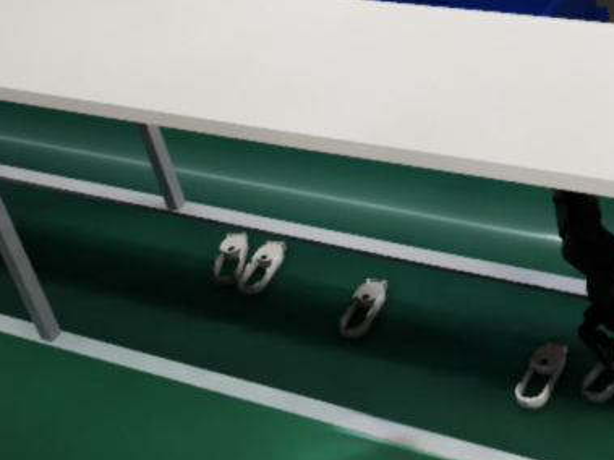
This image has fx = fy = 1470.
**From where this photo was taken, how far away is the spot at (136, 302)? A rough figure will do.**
Approximately 2.9 m.

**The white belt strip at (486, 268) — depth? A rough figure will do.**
That's 2.7 m.

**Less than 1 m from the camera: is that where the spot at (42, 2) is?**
No.

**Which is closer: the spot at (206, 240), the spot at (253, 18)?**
The spot at (253, 18) is in front.

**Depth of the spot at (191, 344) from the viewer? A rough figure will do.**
2.8 m, roughly.

